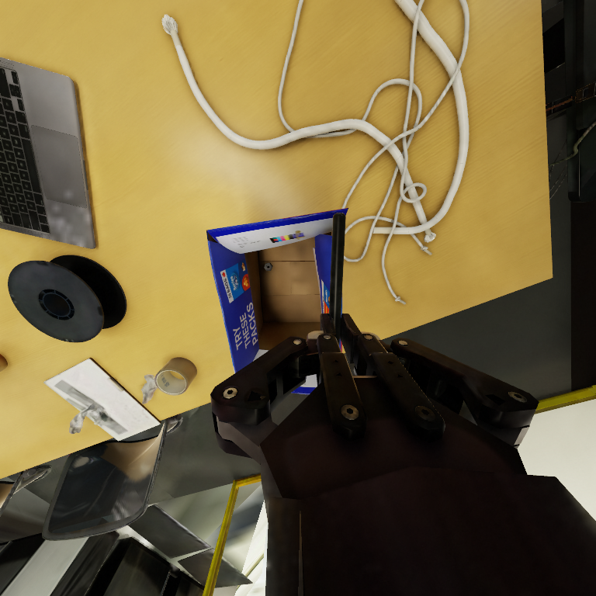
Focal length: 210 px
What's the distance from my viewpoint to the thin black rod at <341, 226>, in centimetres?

15.7 centimetres

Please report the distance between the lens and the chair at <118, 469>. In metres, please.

0.743 metres

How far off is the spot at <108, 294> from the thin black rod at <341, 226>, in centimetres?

62.2 centimetres

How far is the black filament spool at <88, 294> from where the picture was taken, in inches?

17.5 inches

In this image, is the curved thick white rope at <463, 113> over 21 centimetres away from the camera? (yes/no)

yes

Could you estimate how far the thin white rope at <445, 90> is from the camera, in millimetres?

344 millimetres

